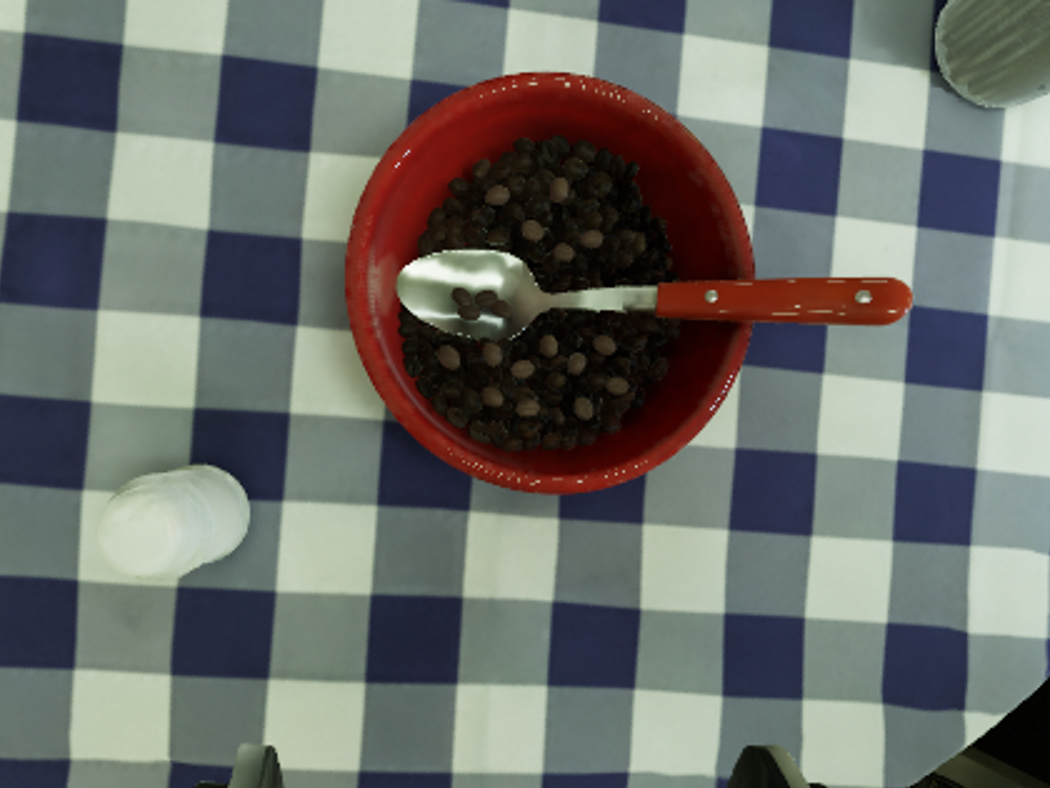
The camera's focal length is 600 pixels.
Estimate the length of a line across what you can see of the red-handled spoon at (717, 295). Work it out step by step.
Real span ≈ 19.4 cm
Edge pixels: (397, 295), (911, 295)
Apparent span = 911 - 397 = 514 px
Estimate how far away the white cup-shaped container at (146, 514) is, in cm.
22.1
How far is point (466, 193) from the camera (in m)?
0.267
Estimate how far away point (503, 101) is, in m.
0.234
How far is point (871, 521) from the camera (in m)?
0.303
